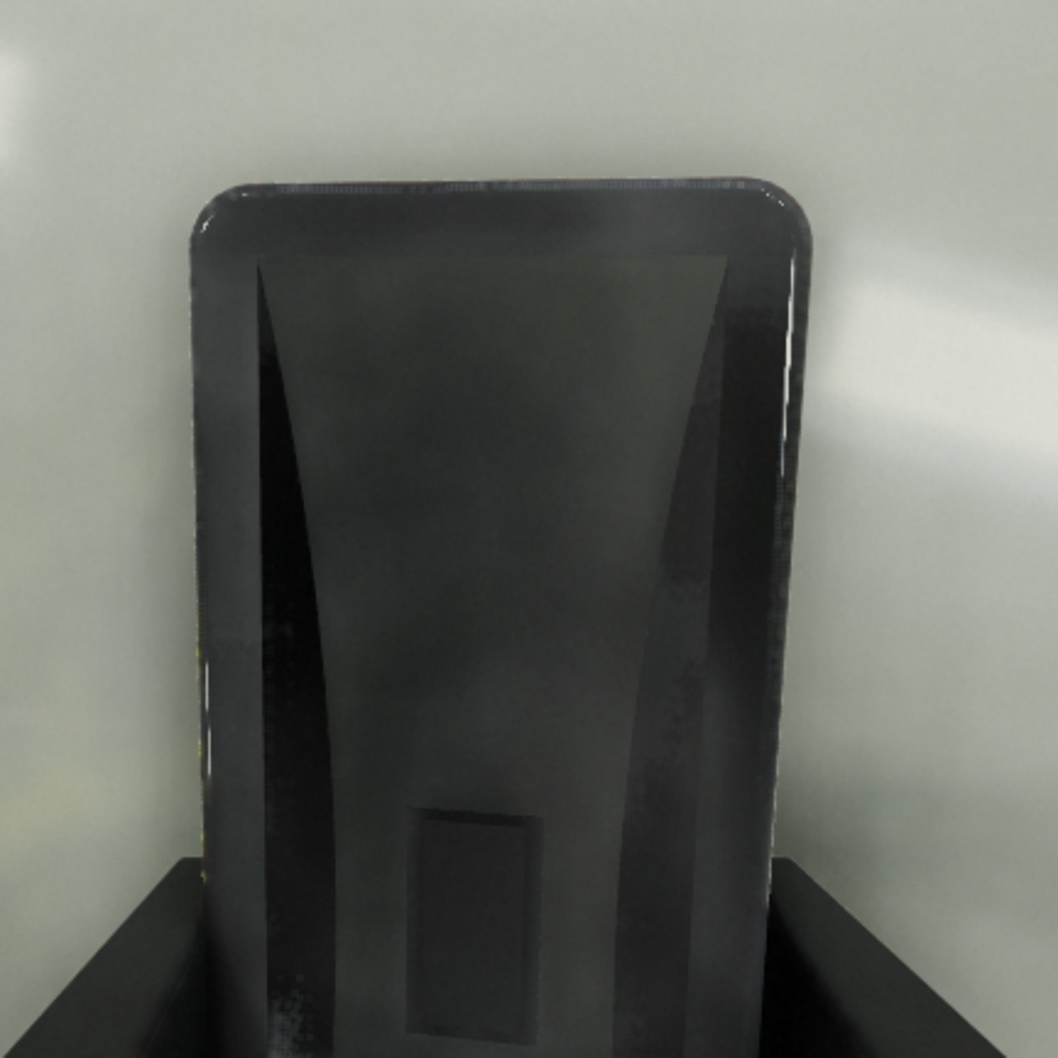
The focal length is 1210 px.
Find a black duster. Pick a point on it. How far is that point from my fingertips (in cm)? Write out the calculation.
Where the fingertips would meet: pixel (462, 897), depth ~ 12.0 cm
Black duster: pixel (495, 586), depth ~ 9.6 cm
Ahead = object depth - fingertip depth = 9.6 - 12.0 = -2.4 cm
Right of the fingertips ~ 0.2 cm
Down from the fingertips ~ -3.2 cm
Straight-line distance = sqrt(ahead**2 + right**2 + down**2) = sqrt((-2.4)**2 + 0.2**2 + (-3.2)**2) = 4.0 cm
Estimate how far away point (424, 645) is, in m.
0.098
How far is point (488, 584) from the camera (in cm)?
9.6
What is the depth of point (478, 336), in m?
0.093
